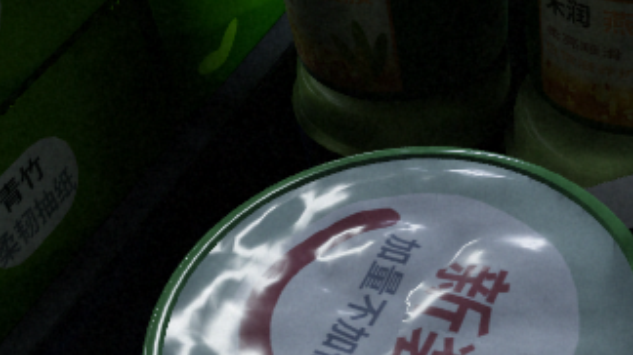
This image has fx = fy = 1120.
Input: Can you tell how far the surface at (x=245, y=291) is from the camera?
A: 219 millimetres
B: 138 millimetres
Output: A: 219 millimetres
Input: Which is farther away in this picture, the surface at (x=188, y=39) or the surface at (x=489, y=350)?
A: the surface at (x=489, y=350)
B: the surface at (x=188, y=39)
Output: B: the surface at (x=188, y=39)
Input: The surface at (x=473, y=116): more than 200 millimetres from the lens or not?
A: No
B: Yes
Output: B: Yes
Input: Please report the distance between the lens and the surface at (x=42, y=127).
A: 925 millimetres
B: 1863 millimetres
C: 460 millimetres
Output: C: 460 millimetres
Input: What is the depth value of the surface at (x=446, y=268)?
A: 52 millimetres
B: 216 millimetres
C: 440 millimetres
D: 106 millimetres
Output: B: 216 millimetres
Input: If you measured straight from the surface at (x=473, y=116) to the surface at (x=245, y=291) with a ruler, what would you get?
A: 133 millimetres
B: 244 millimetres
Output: B: 244 millimetres
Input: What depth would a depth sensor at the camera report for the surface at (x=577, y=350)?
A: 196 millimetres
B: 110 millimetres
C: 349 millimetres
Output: A: 196 millimetres
